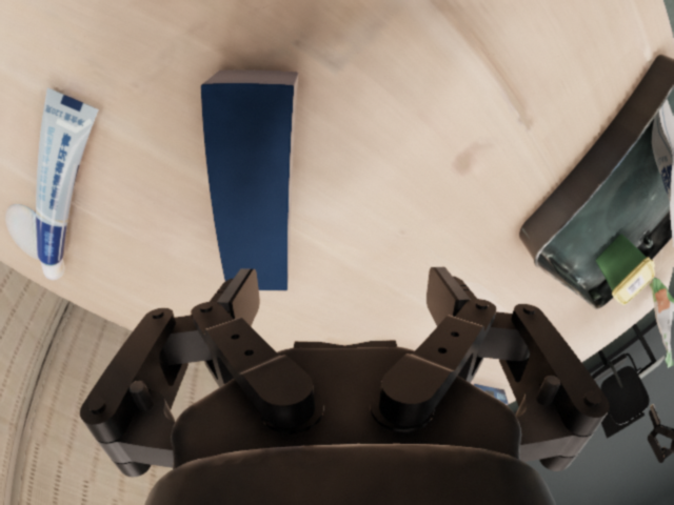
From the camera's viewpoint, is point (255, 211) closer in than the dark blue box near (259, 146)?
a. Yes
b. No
b. No
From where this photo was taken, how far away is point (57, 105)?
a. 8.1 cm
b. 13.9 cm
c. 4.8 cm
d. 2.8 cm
b. 13.9 cm
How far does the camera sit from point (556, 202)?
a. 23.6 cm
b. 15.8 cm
a. 23.6 cm
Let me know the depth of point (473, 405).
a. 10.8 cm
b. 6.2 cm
b. 6.2 cm
